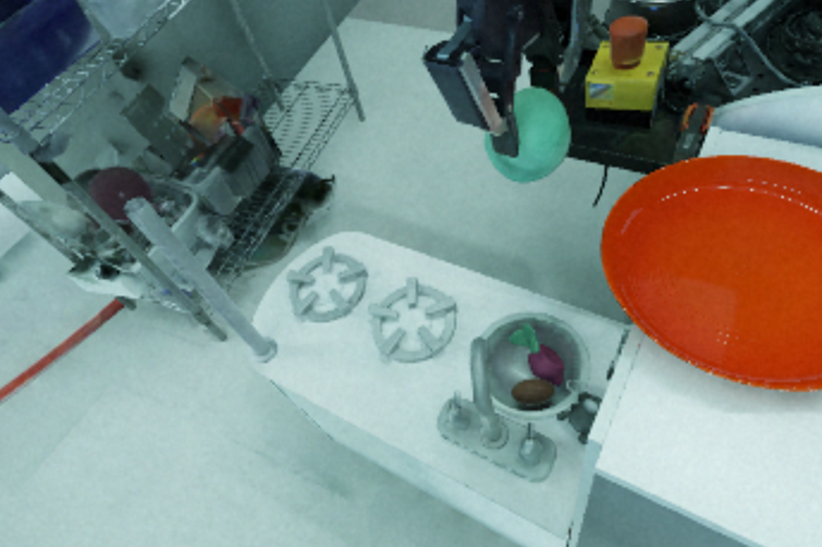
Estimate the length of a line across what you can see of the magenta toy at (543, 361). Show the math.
Physical size ≈ 9.8 cm
Edges: (514, 332), (563, 381)
Size in the image = √((563 - 514)² + (381 - 332)²) = 69 px
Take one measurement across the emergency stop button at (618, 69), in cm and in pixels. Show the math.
Physical size ≈ 7.4 cm
Edges: (592, 66), (663, 75)
Size in the image = √((663 - 592)² + (75 - 66)²) = 72 px
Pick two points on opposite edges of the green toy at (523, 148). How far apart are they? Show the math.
Physical size ≈ 6.4 cm
Edges: (504, 174), (558, 101)
Size in the image = √((558 - 504)² + (174 - 101)²) = 91 px
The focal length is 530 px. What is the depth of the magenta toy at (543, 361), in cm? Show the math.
Distance from the camera = focal length × physical size / size in the image = 530 × 9.8 / 69 = 75.3 cm
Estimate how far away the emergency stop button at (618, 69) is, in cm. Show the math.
Distance from the camera = focal length × physical size / size in the image = 530 × 7.4 / 72 = 54.5 cm
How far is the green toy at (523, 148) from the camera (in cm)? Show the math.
Distance from the camera = focal length × physical size / size in the image = 530 × 6.4 / 91 = 37.3 cm
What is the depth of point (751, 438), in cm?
30.0
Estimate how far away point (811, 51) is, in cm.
57.0
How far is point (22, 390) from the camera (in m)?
1.472
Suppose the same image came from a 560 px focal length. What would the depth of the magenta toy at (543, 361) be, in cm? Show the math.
Distance from the camera = focal length × physical size / size in the image = 560 × 9.8 / 69 = 79.5 cm
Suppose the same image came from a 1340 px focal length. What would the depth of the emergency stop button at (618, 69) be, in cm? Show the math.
Distance from the camera = focal length × physical size / size in the image = 1340 × 7.4 / 72 = 137.7 cm
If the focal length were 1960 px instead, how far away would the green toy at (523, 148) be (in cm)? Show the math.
Distance from the camera = focal length × physical size / size in the image = 1960 × 6.4 / 91 = 137.8 cm
